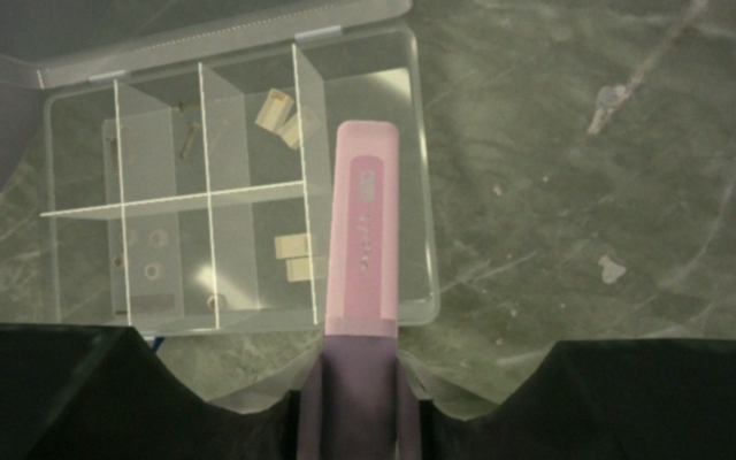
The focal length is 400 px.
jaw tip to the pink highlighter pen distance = 4 centimetres
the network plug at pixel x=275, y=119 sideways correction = 5 centimetres left
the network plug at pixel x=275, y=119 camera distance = 22 centimetres
